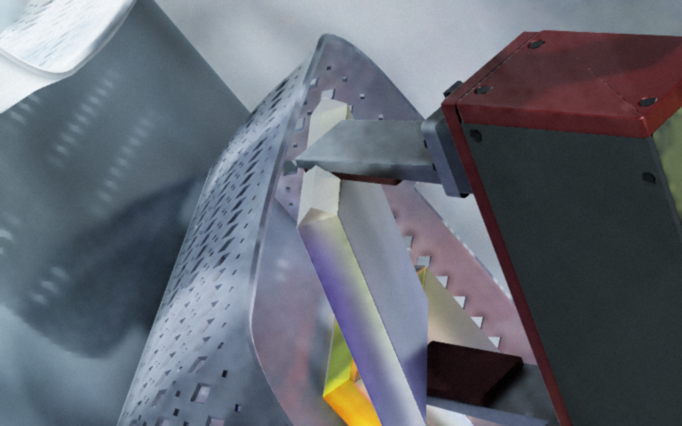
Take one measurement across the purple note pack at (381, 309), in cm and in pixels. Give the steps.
Actual size ≈ 8.9 cm
Opposite edges: (323, 169), (426, 418)
Size in pixels = √((426 − 323)² + (418 − 169)²) = 269 px
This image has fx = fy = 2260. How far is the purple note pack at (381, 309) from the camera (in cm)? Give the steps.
Depth = focal length × actual size / size in pixels = 2260 × 8.9 / 269 = 74.8 cm
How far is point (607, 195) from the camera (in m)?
0.618
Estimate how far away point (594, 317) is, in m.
0.653
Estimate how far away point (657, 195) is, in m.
0.605
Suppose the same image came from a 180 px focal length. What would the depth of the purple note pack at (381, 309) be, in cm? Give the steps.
Depth = focal length × actual size / size in pixels = 180 × 8.9 / 269 = 6.0 cm
